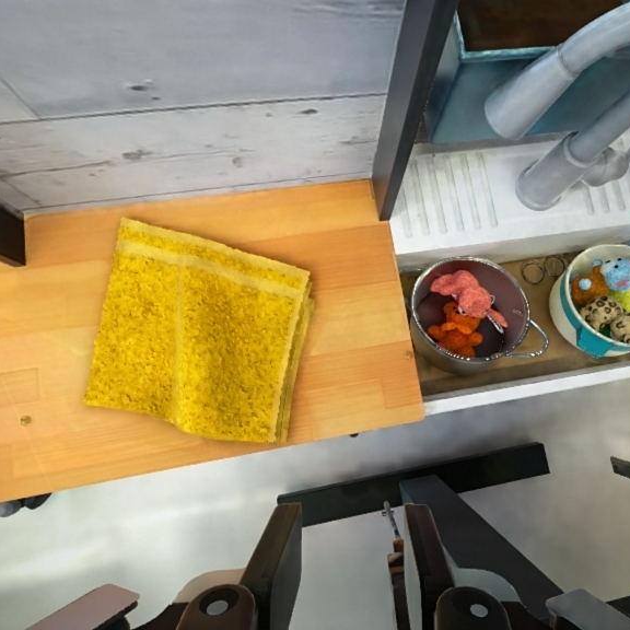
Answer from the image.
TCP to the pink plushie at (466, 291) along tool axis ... 30.9 cm
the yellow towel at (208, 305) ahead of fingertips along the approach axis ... 21.4 cm
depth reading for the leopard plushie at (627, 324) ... 41.5 cm
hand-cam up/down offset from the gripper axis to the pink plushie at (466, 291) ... Up: 9.9 cm
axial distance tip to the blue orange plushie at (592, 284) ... 33.1 cm
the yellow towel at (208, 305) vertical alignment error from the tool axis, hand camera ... Up: 7.9 cm
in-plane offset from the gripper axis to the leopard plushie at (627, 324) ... Right: 28.0 cm / up: 6.4 cm
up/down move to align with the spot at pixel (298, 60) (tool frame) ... Up: 22.8 cm
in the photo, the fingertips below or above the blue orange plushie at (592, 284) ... Below
